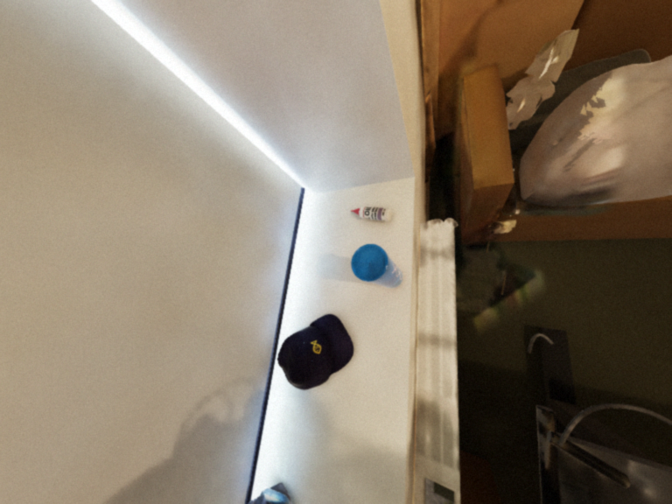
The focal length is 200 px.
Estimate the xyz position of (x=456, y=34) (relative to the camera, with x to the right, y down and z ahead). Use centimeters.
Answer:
(42.4, -76.6, 68.9)

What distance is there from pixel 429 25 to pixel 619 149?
2.200ft

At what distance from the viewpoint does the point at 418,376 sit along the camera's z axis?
0.628 metres

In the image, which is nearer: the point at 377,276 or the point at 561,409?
the point at 377,276

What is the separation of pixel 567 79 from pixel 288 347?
1.370 metres

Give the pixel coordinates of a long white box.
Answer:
(436, 319)

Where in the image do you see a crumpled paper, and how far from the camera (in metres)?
(546, 61), 0.651 metres

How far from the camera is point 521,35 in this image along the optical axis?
67.2cm

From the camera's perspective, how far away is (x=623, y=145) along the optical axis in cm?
50.0

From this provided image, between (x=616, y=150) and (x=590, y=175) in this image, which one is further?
(x=590, y=175)

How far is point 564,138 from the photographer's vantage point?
0.577m

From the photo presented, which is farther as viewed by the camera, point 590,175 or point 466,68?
point 466,68

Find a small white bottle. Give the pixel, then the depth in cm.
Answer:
[363, 212], 65.2 cm

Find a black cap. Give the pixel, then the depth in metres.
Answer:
[325,353], 0.579 metres

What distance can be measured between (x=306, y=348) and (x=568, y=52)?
122.7cm

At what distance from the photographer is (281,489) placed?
572 millimetres

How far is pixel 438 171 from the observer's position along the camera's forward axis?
4.554ft

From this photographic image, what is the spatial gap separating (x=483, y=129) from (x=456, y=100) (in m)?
0.318

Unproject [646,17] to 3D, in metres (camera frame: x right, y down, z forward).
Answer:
(0.956, -0.721, 0.603)

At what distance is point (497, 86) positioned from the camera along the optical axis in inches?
28.75

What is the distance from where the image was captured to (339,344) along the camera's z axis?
1.948ft
